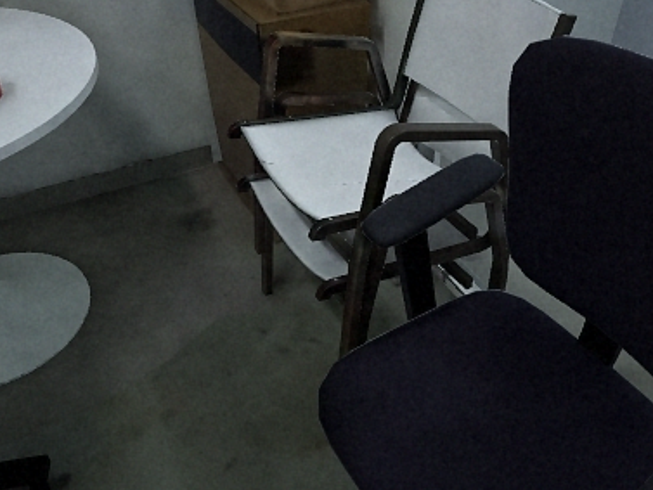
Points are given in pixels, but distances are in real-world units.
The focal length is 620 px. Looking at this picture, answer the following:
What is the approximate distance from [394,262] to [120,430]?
0.800 metres

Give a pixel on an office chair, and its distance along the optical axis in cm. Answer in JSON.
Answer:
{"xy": [617, 239], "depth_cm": 91.5}

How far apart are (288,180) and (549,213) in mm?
596

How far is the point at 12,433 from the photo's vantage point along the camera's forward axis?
1550 mm

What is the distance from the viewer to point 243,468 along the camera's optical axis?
147.5 cm

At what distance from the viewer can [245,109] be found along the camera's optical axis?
1.909 meters

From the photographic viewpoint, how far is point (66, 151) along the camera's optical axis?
2.135 m

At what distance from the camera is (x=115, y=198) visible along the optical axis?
89.34 inches

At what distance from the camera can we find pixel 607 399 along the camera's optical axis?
1.007m

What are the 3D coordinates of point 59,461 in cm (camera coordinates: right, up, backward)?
(-62.9, -50.9, -149.4)

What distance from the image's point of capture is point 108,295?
1.901 meters

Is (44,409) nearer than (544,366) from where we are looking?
No

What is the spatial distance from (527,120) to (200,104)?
5.212ft

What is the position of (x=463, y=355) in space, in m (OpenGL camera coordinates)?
(0.237, -0.191, -1.071)

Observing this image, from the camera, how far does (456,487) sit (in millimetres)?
896

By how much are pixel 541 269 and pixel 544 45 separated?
16.72 inches

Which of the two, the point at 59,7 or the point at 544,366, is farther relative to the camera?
the point at 59,7

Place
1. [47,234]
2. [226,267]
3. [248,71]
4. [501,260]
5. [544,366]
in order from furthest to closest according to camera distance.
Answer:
[47,234]
[226,267]
[248,71]
[501,260]
[544,366]
